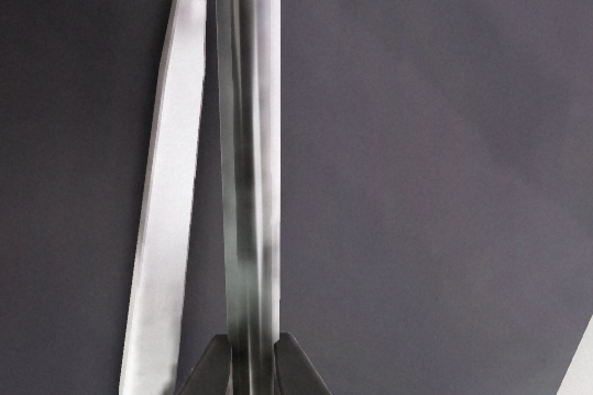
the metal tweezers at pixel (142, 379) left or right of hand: left
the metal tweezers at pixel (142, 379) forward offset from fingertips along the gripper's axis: 0.04 m
